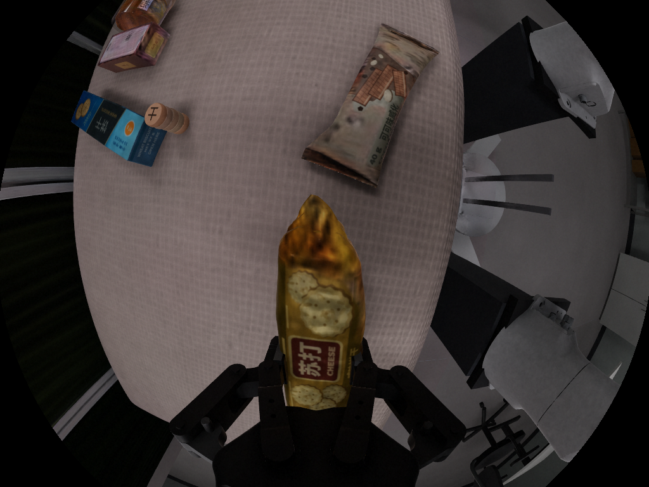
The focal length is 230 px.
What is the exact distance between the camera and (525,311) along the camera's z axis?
0.23 m

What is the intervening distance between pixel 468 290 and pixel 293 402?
35.1 centimetres

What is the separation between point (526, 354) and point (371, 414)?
283mm

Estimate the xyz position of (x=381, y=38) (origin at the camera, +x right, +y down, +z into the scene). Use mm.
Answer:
(60, -213, 163)

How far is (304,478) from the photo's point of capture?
0.05 meters

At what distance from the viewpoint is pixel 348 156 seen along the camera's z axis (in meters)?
0.20

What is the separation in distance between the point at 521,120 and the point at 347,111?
455 mm

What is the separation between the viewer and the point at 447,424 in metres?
0.07

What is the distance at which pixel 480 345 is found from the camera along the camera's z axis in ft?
0.90

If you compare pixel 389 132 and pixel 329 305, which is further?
pixel 389 132

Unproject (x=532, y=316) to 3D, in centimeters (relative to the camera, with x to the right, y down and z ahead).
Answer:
(30.2, 10.6, 21.8)

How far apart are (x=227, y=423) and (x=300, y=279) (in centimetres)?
9.2

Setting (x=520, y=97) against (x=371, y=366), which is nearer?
(x=371, y=366)

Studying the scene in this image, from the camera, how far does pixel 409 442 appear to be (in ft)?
0.24

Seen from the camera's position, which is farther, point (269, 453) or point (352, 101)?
point (352, 101)

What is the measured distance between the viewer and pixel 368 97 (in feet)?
0.57

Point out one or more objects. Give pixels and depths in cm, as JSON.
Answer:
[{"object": "blue cookie box", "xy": [123, 127], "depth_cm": 15.5}, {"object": "pink-purple box", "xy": [146, 58], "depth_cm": 15.6}, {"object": "beige-brown snack packet", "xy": [364, 141], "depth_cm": 18.8}, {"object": "golden snack packet", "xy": [317, 379], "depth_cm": 12.8}]

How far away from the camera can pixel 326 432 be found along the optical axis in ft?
0.24
